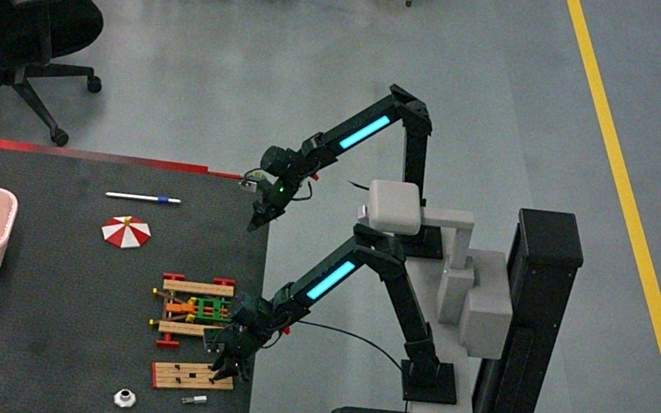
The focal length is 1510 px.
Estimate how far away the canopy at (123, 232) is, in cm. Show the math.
Actual size ≈ 11.2 cm
Opposite edges: (103, 234), (149, 230)
Size in pixels = √((149 − 103)² + (234 − 230)²) = 46 px
Distance from the camera = focal length × actual size ÷ size in pixels = 1510 × 11.2 ÷ 46 = 367.7 cm
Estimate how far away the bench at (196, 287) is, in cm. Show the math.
Actual size ≈ 16.3 cm
Opposite edges: (164, 284), (232, 291)
Size in pixels = √((232 − 164)² + (291 − 284)²) = 68 px
Distance from the camera = focal length × actual size ÷ size in pixels = 1510 × 16.3 ÷ 68 = 362.0 cm
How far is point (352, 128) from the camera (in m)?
3.497
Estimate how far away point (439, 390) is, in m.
3.344
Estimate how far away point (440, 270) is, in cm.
369.1
